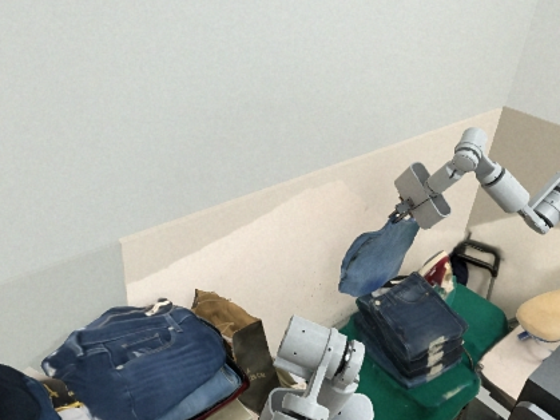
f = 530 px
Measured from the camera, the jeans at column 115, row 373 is 0.97 meters away.
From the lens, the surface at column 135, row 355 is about 1.01 meters away.
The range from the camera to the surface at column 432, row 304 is 1.75 meters.
